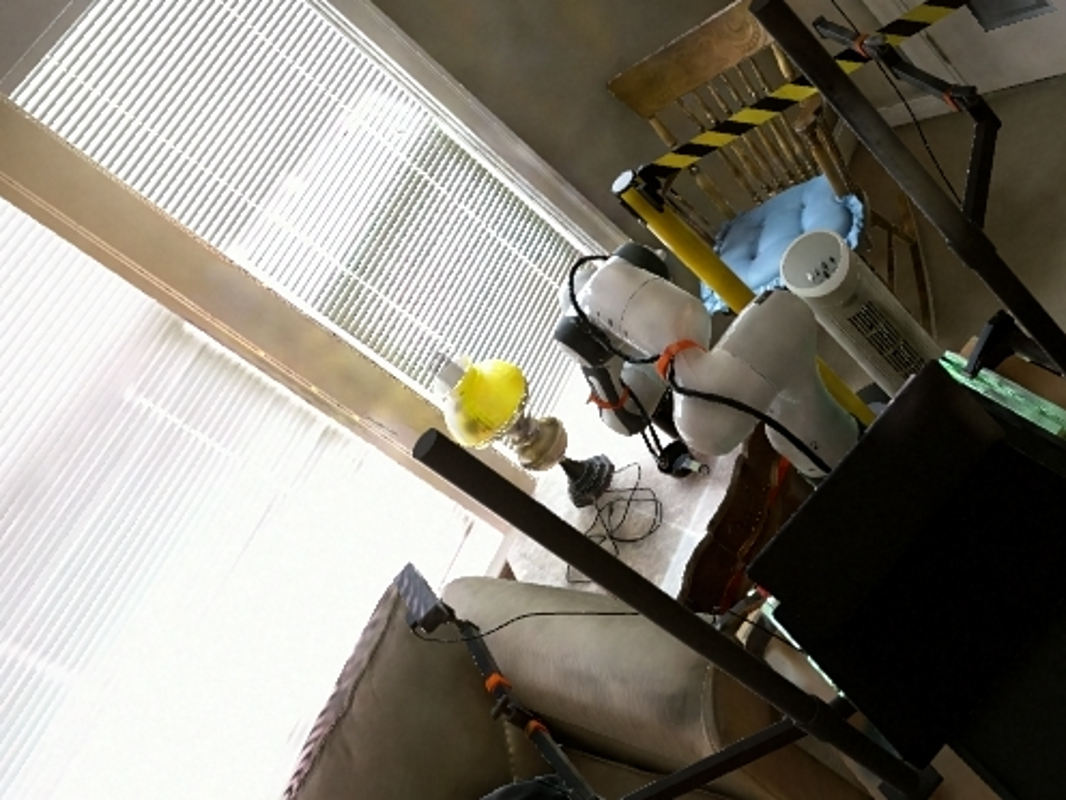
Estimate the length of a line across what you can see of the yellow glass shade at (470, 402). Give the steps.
True span ≈ 18.9 cm
Endpoints: (447, 426), (510, 363)
Span in the image = sqrt((510 - 447)^2 + (426 - 363)^2) = 89 px
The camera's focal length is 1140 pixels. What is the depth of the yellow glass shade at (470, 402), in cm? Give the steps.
Depth = focal length * true span / span in the image = 1140 * 18.9 / 89 = 242.1 cm
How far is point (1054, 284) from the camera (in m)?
2.802
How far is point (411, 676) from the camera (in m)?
2.152
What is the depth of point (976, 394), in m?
1.479
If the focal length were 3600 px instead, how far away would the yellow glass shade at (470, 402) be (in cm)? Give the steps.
Depth = focal length * true span / span in the image = 3600 * 18.9 / 89 = 764.5 cm
